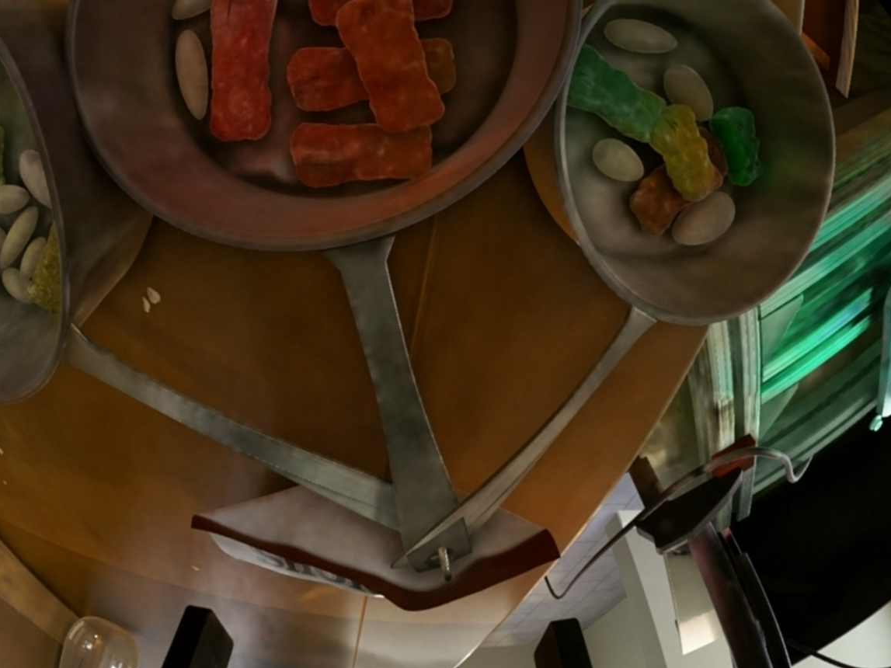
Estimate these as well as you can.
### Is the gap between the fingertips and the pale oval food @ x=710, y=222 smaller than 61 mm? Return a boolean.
false

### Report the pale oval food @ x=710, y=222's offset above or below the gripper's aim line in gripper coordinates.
101 mm up

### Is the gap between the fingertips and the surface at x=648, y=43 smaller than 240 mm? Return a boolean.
true

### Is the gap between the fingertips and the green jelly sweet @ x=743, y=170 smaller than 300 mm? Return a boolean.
true

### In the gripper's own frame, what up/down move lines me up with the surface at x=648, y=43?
135 mm up

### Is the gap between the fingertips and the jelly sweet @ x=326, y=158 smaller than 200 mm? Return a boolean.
true

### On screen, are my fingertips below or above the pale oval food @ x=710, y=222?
below

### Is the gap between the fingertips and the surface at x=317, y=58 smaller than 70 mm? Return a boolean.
false

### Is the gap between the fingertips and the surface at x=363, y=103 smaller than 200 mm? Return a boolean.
true

